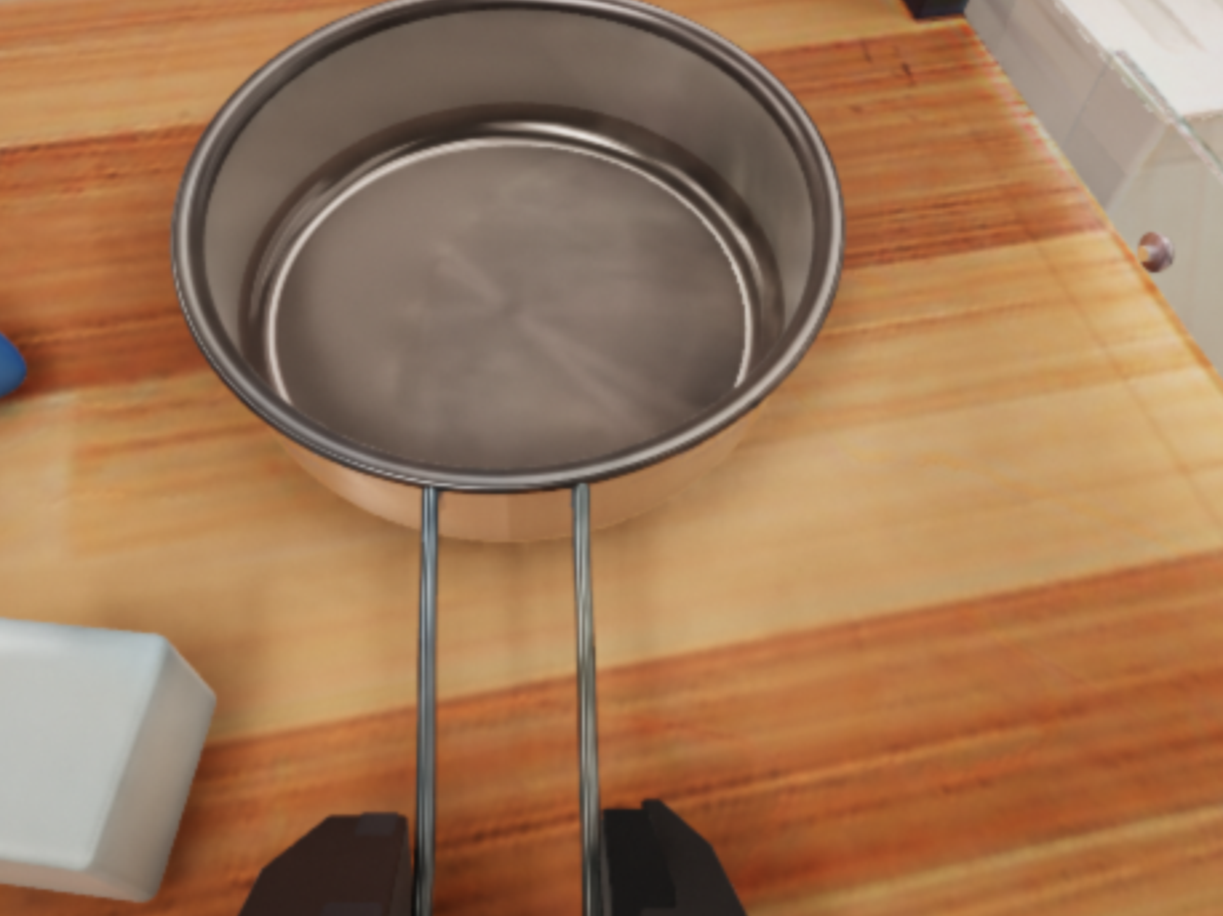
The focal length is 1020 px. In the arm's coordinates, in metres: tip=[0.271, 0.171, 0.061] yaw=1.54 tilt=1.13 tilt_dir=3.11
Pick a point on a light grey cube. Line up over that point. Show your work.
Light grey cube: at (46, 802)
Going straight down, the gripper lands at: (511, 902)
Error right in the image ≈ -0.048 m
Error up in the image ≈ 0.007 m
Image right, in the arm's axes = (cos(yaw), sin(yaw)) = (cos(1.54), sin(1.54)) = (0.031, 1.000)
Image up, in the arm's axes = (-sin(yaw), cos(yaw)) = (-1.000, 0.031)
Move = error right * image right + error up * image up = -0.048 * (0.031, 1.000) + 0.007 * (-1.000, 0.031) = (-0.008, -0.048) m
Goal = tip + move = (0.271, 0.171) + (-0.008, -0.048) = (0.263, 0.123) m
Distance to move = sqrt((-0.008)^2 + (-0.048)^2) = 0.049 m
Lined up already (within 0.02 m)? 0.049 >= 0.02, so no
